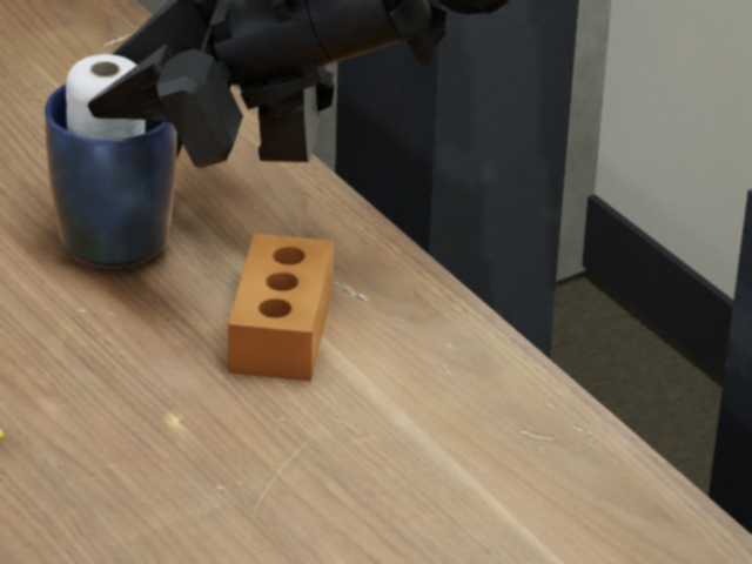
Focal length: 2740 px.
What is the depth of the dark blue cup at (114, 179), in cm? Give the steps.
Real size ≈ 8.1 cm
Endpoints: (48, 169), (173, 189)
Size in the image = sqrt((173 - 48)^2 + (189 - 169)^2) = 127 px
Depth = focal length * real size / size in the image = 2740 * 8.1 / 127 = 174.8 cm
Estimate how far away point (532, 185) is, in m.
2.30
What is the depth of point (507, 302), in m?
2.36
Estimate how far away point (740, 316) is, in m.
1.93
